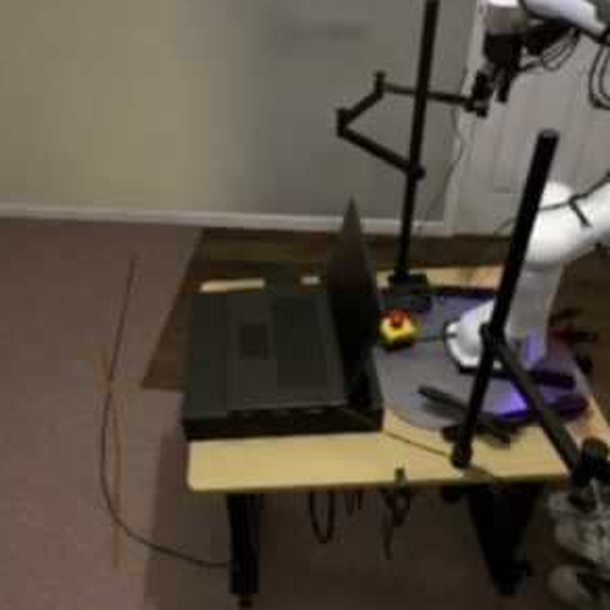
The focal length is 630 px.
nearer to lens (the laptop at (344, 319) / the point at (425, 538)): the laptop at (344, 319)
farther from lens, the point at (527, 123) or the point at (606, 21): the point at (527, 123)
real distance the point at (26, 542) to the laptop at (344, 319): 1.36 m
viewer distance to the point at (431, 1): 1.31 m
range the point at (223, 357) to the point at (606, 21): 0.97 m
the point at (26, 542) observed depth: 1.97 m
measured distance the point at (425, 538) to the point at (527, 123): 1.80 m
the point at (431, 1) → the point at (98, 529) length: 1.79 m
